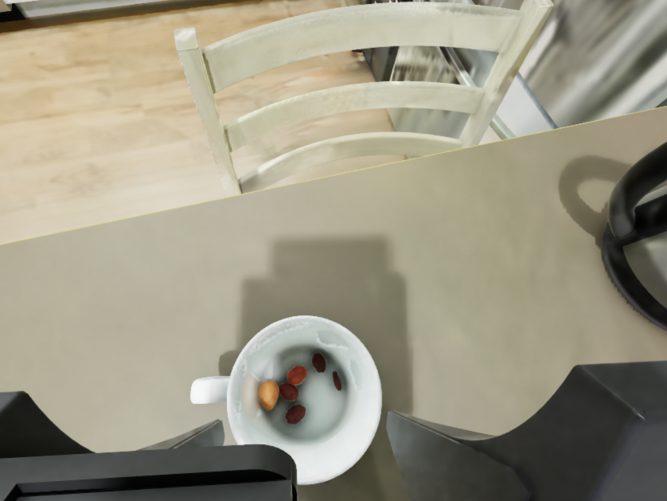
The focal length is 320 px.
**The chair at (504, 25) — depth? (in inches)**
18 in.

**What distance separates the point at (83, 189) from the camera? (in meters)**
1.30 m.

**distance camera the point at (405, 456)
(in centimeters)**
13 cm.

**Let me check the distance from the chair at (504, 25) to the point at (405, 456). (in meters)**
0.53 m.

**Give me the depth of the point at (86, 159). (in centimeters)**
135 cm.

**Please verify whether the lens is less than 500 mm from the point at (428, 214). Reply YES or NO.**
YES.

